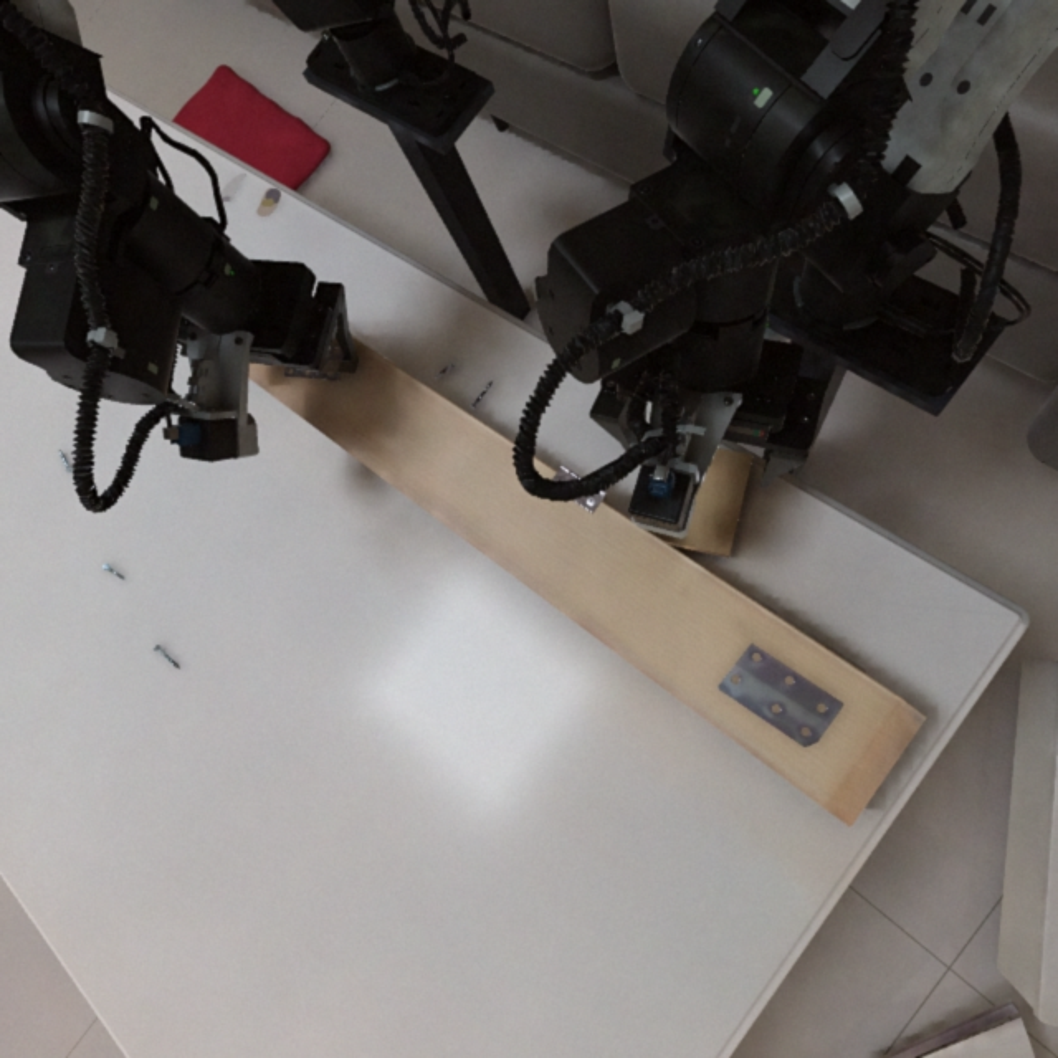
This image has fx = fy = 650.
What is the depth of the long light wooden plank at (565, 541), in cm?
46.0
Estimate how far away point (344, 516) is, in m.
0.586
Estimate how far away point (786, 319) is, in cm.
49.9
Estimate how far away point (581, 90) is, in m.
0.878
